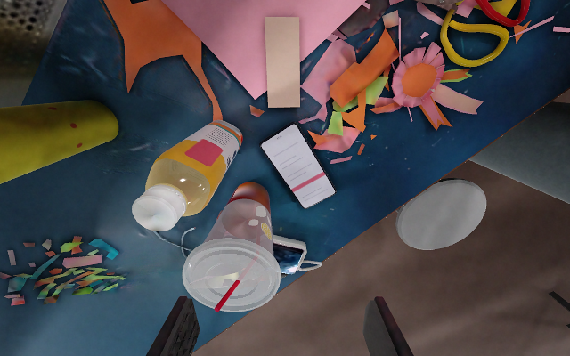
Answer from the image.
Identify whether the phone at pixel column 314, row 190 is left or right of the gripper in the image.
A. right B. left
A
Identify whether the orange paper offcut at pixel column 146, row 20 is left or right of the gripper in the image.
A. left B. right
A
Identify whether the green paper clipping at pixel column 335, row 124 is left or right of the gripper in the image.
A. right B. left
A
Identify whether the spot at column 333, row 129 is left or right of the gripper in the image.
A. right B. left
A
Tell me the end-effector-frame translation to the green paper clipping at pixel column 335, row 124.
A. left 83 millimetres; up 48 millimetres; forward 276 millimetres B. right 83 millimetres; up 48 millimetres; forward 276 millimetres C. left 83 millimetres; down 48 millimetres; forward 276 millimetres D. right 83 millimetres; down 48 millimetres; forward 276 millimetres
B
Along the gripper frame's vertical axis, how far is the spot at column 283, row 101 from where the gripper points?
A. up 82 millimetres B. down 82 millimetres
A
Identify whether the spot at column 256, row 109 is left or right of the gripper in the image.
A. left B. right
A
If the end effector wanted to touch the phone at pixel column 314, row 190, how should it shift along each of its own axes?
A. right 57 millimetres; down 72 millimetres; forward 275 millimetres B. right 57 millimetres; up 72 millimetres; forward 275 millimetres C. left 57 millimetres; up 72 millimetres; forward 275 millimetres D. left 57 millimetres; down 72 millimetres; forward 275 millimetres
A
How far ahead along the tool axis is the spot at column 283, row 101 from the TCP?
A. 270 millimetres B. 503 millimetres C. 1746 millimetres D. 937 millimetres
A
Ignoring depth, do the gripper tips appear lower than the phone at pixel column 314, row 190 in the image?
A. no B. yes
B
